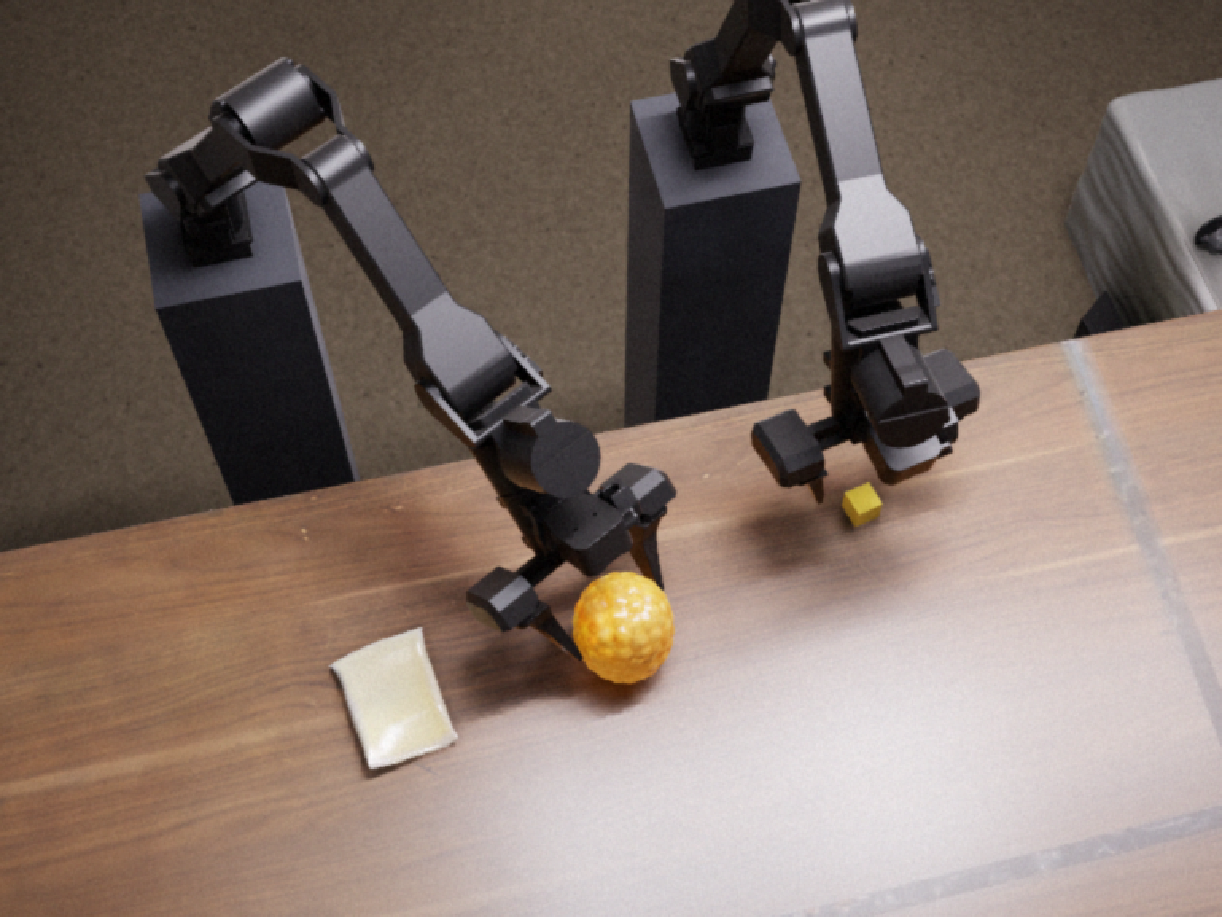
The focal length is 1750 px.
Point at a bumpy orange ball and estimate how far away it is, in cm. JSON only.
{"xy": [619, 642], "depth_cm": 140.1}
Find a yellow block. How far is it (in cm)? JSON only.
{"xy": [867, 507], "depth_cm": 153.3}
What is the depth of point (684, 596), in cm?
151.8
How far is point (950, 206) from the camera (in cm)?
280.2
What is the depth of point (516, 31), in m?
2.979
